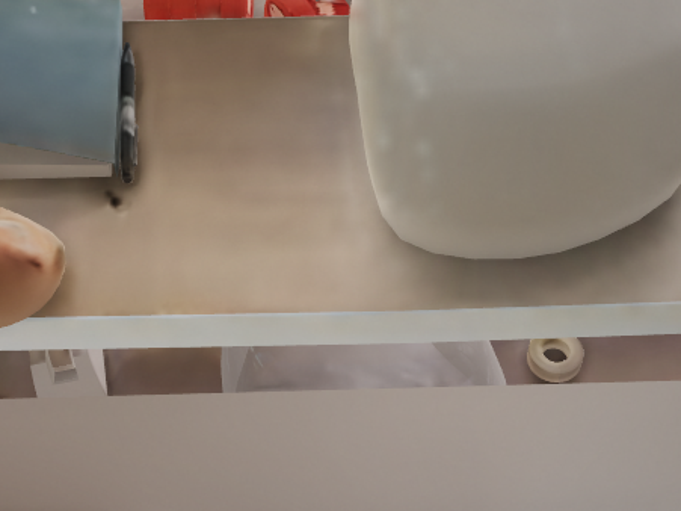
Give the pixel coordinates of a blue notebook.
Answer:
[41,117]

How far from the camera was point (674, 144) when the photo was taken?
2.355 ft

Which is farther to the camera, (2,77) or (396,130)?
(2,77)

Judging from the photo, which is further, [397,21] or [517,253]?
[517,253]

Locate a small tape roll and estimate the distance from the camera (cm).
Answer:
[573, 349], 104.1 cm

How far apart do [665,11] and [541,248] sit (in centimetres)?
17.4

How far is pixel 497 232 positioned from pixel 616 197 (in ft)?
0.27

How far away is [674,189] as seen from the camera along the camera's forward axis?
774 mm

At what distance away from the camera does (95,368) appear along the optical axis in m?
1.01

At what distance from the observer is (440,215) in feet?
2.35

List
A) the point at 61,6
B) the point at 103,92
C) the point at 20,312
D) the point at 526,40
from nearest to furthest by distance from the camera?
the point at 526,40
the point at 20,312
the point at 103,92
the point at 61,6

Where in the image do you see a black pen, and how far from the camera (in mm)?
[129, 64], 871 mm

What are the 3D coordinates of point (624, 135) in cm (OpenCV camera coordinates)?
(18.0, -7.6, 69.0)

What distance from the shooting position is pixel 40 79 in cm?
83.8

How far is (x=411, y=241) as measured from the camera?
0.76 metres

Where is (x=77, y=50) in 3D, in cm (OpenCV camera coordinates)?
(-20.8, -16.2, 86.8)

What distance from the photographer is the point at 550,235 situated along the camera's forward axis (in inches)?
28.73

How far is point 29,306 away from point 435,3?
0.33m

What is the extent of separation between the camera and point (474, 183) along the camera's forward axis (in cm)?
69.2

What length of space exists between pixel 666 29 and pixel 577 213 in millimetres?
129
